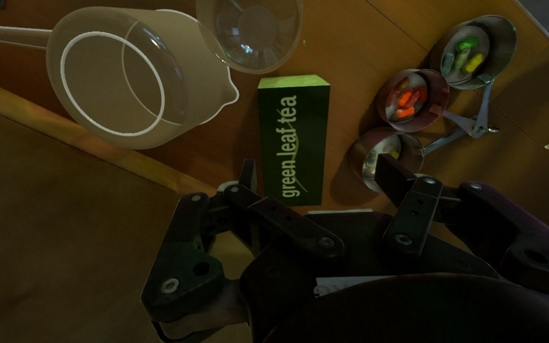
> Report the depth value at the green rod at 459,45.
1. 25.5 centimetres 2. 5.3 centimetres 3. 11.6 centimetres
1
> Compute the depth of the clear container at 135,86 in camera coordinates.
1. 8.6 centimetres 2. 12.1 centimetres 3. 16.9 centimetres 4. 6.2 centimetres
3
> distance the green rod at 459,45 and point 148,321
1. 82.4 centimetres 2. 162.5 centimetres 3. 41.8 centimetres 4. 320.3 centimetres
3
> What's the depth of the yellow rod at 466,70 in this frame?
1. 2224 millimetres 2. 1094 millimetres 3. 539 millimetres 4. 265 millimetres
4
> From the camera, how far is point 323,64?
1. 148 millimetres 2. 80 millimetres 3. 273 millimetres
3
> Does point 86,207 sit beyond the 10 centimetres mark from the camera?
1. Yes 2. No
1
